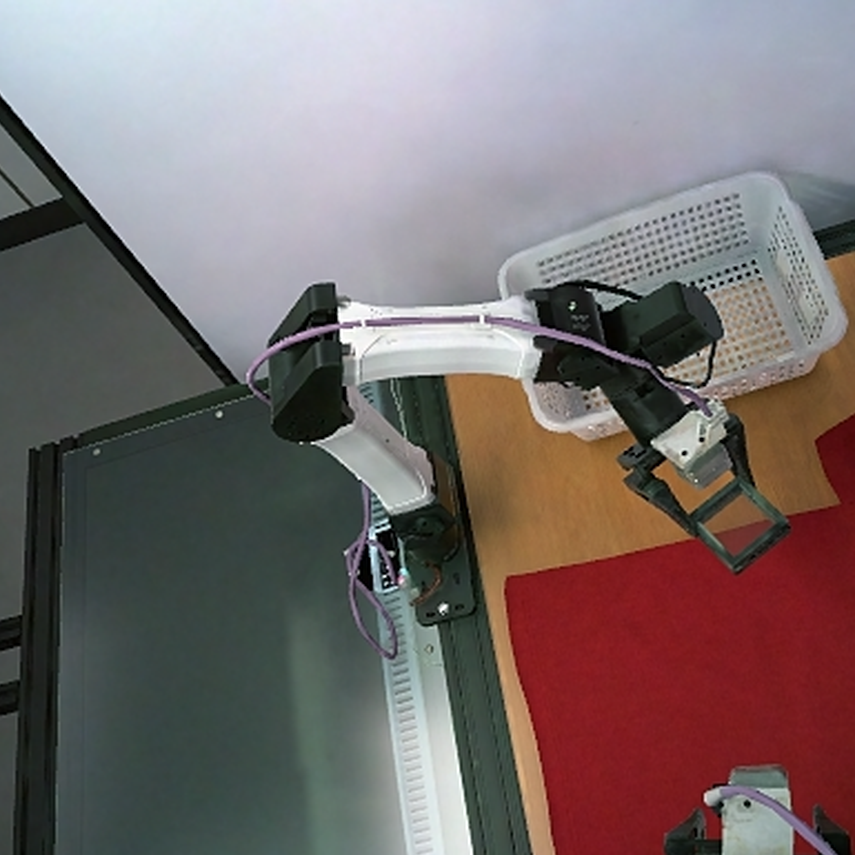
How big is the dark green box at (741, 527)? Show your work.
Real span ≈ 7.3 cm
Edges: (710, 496), (765, 551)
Span in the image = √((765 - 710)² + (551 - 496)²) = 78 px
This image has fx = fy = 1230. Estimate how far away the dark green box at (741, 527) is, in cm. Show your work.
Depth = focal length × real span / span in the image = 1230 × 7.3 / 78 = 115.1 cm
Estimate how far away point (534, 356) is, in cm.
109.0
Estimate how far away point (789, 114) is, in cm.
137.5
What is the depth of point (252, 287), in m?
1.500
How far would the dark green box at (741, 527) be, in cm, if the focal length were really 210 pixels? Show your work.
Depth = focal length × real span / span in the image = 210 × 7.3 / 78 = 19.7 cm
